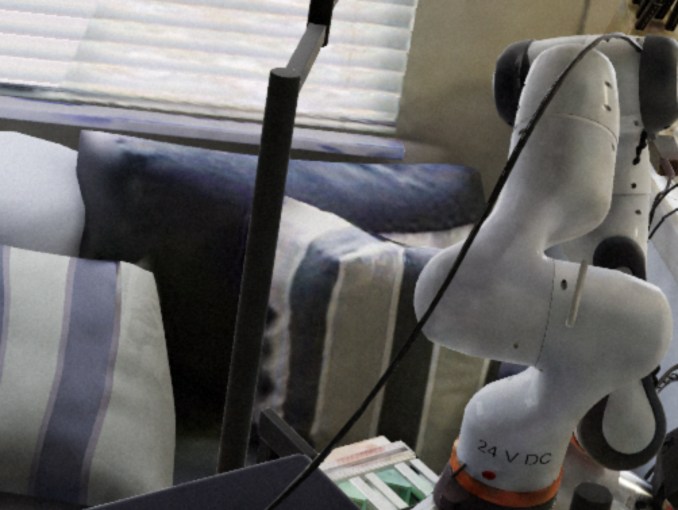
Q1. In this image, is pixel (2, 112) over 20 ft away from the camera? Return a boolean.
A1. False

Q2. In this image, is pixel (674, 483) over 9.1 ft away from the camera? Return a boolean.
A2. False

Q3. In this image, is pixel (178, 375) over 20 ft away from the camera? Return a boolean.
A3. False

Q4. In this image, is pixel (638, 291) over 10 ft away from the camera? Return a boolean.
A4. False

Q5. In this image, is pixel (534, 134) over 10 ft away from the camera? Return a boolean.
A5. False

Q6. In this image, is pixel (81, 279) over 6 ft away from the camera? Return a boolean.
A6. True

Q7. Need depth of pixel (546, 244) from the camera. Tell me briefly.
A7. The photo places pixel (546, 244) at a depth of 4.9 ft.

